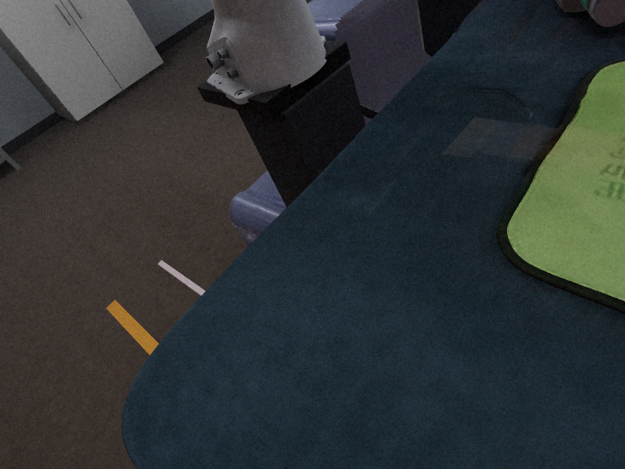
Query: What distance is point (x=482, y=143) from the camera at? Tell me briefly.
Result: Close to 15.2 inches.
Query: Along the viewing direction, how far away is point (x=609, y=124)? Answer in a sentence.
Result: I'd estimate 13.6 inches.
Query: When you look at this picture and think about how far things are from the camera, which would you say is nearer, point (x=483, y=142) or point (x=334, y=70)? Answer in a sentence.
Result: Point (x=483, y=142) is nearer.
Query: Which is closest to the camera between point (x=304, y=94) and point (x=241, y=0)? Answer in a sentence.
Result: The closer one is point (x=241, y=0).
